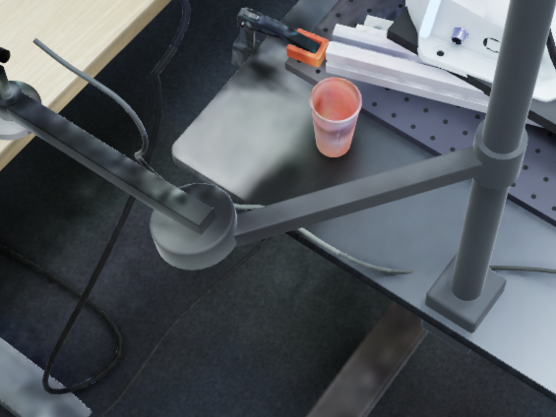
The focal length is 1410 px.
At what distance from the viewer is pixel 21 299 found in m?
2.251

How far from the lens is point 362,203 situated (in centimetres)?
116.9

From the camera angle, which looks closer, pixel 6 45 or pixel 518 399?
pixel 6 45

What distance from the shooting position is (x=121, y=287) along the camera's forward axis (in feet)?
7.406

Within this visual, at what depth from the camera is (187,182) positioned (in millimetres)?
2348

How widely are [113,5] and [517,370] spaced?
57.0 cm

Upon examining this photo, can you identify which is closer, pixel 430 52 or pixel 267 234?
pixel 267 234

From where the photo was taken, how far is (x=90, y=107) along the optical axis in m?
2.423

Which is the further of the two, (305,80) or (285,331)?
(285,331)

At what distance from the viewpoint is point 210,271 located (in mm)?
2268

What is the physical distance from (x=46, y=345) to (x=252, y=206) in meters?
0.921

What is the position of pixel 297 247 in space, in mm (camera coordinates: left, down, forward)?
(-32, 63, 2286)

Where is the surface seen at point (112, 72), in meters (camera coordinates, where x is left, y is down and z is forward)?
(0.288, -0.237, 2.457)

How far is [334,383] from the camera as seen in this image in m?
2.074

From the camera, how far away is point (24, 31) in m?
1.488

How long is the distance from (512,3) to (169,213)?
331 millimetres

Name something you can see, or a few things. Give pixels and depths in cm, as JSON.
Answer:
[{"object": "red cup", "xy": [336, 94], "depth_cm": 148.9}]

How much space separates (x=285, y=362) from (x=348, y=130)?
0.792 m
